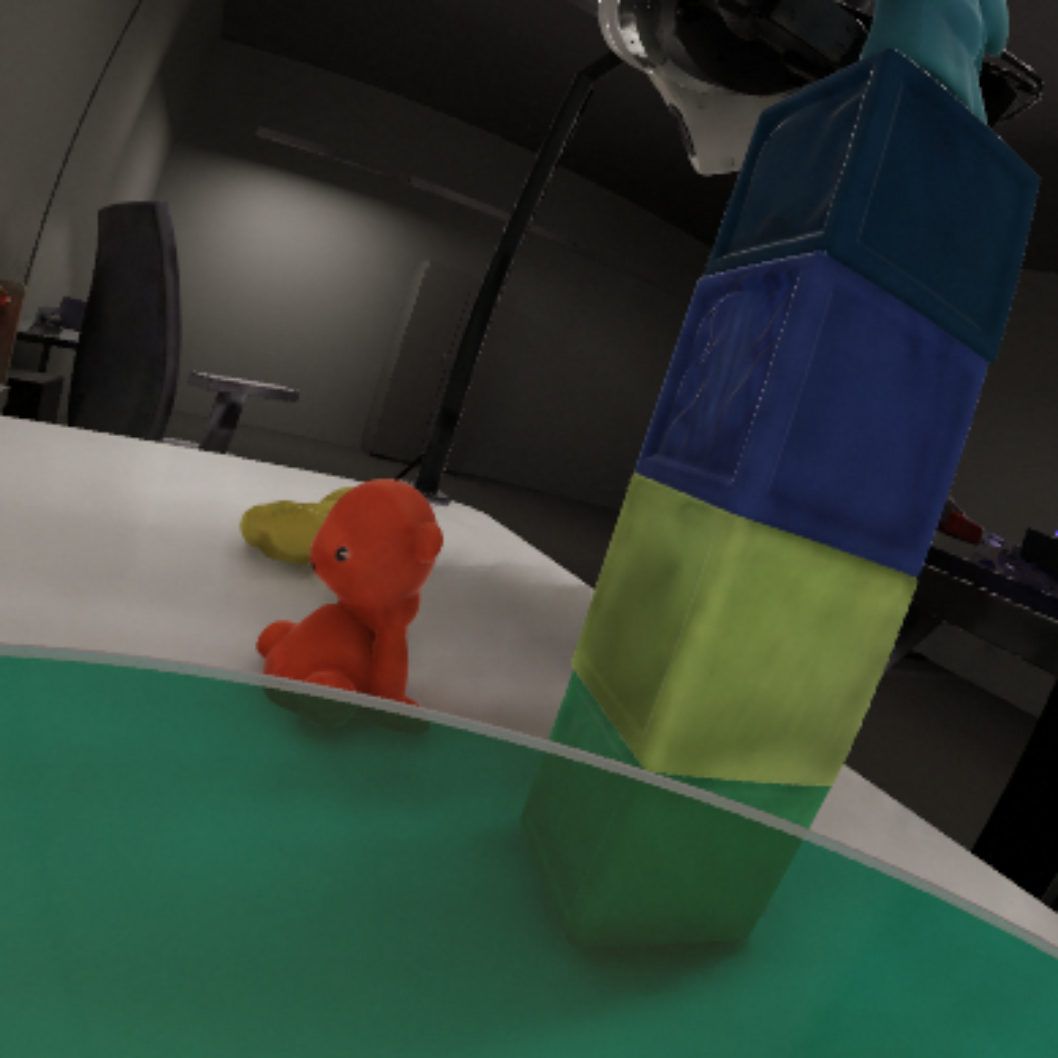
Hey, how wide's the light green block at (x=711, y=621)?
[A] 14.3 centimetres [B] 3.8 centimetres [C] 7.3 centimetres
[C] 7.3 centimetres

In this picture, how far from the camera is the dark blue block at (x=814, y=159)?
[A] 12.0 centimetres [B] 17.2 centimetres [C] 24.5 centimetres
[A] 12.0 centimetres

